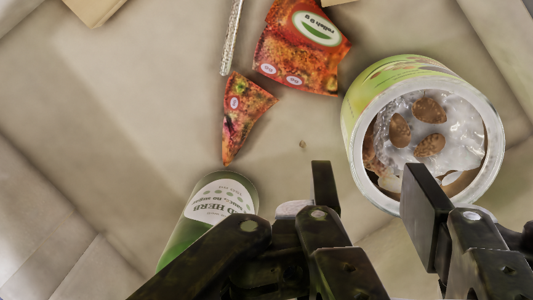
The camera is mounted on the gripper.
How far should the hand move laterally to line up with the almond @ x=397, y=130?
=> Right by 37 mm
Does the end effector need a leftward or rightward shift to align with the red packet @ x=309, y=71?
=> Left
How far in the gripper's pointing direction does the almond @ x=397, y=130 lie beyond the fingertips?
=> About 103 mm
Tell me the horizontal and vertical moves to align the end effector with the red sachet @ x=300, y=6.
=> Left by 19 mm, up by 53 mm
